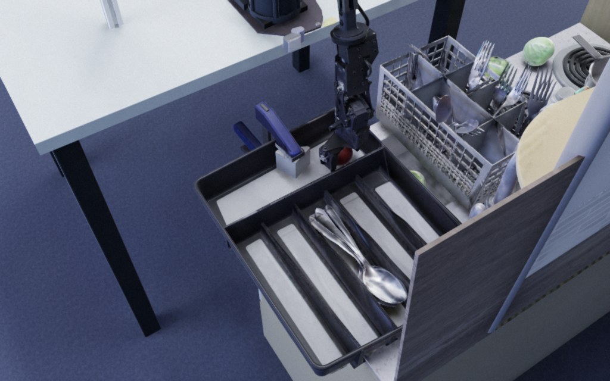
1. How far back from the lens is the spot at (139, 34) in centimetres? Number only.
102.7
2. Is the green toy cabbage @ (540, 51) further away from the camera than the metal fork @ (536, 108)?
Yes
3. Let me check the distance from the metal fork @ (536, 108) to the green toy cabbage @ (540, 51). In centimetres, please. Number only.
25.3
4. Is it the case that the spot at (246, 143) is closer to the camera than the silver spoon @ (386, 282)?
No
